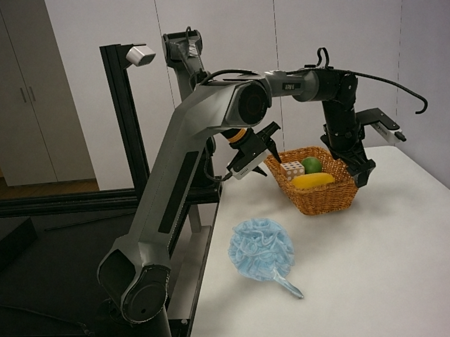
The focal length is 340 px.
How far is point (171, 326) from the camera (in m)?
0.531
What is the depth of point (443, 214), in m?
0.774
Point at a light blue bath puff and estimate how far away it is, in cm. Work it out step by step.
Location: (261, 244)
Edge pixels: (261, 281), (281, 226)
Size in pixels = √((281 − 261)² + (281 − 226)²) = 59 px
Physical size ≈ 11.1 cm
Depth = focal length × physical size / size in pixels = 340 × 11.1 / 59 = 64.0 cm
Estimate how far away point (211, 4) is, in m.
1.148
